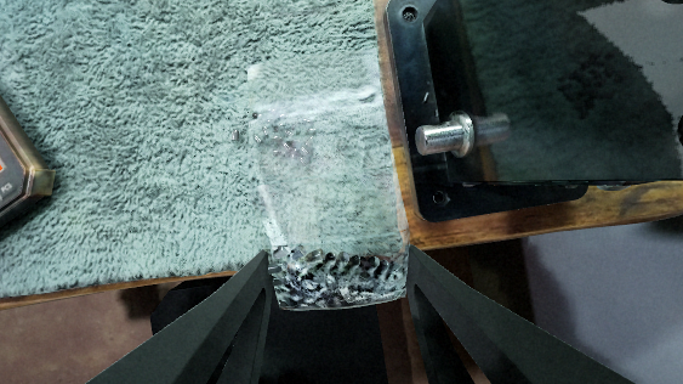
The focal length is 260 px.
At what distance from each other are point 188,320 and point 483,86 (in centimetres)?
14.1

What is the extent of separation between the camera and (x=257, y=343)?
0.284ft

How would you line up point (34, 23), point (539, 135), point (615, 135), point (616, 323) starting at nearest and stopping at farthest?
point (615, 135)
point (539, 135)
point (34, 23)
point (616, 323)

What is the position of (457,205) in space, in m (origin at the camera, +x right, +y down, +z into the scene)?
(0.074, 0.009, 0.175)

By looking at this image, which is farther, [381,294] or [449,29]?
[449,29]

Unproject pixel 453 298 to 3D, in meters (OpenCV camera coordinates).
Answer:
(0.028, 0.027, 0.069)

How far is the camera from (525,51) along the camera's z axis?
96 millimetres

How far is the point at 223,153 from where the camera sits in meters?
0.17

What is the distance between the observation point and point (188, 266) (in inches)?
6.88

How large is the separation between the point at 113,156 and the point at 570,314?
780 millimetres

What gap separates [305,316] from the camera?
0.70 metres

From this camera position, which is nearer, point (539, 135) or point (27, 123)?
point (539, 135)

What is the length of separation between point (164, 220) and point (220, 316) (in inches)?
5.75

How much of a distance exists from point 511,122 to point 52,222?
0.28 m

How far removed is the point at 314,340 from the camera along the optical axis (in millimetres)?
702

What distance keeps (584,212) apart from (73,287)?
0.35 meters

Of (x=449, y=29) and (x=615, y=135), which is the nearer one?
(x=615, y=135)

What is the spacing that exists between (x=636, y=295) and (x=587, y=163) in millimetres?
543

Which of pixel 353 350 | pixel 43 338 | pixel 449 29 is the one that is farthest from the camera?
pixel 43 338

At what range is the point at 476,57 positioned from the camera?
12.4 cm

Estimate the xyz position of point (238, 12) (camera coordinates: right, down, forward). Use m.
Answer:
(-0.071, -0.121, 0.169)

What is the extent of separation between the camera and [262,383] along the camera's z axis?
68.7cm

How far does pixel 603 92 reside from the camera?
0.07 m
